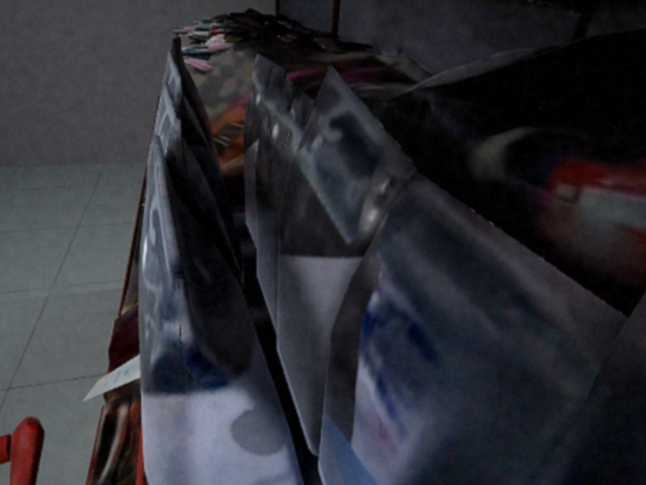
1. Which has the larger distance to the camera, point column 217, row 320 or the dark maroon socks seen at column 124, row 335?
the dark maroon socks seen at column 124, row 335
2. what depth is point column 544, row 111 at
279 mm
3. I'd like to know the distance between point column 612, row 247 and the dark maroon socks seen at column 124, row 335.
652 mm
